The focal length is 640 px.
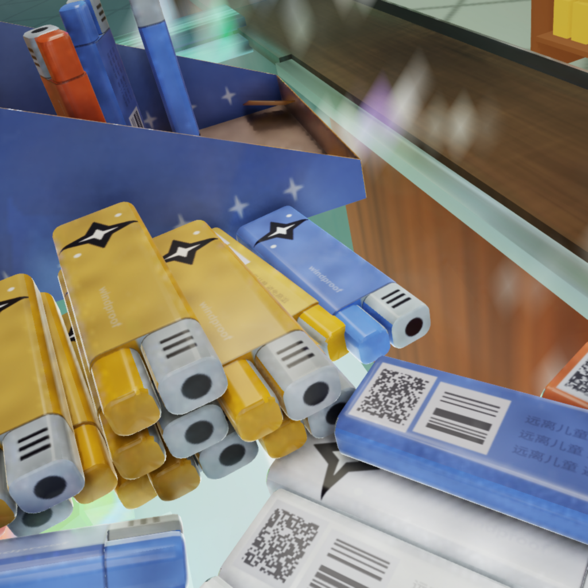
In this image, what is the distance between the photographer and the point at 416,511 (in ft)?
0.429

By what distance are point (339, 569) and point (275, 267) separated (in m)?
0.110

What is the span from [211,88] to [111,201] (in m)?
0.138

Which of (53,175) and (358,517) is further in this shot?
(53,175)

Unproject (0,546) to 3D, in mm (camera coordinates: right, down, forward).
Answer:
(-57, 50, 126)

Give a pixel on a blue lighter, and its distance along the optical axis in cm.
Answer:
(150, 12), 26.7 cm

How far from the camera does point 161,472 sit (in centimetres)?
13.8

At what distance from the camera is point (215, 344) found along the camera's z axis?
14.7 centimetres

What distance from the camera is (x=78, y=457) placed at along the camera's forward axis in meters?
0.138

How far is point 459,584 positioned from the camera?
11.7 cm

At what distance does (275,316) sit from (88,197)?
108 millimetres

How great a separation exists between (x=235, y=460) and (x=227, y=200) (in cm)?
12.1

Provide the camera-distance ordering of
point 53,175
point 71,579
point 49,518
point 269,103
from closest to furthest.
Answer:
point 71,579
point 49,518
point 53,175
point 269,103

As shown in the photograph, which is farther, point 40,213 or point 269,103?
point 269,103

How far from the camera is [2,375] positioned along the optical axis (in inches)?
6.04

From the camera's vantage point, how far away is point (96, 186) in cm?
22.5

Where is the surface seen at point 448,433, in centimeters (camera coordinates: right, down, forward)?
(3.1, 2.8, 12.9)

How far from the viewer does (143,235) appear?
0.558 feet
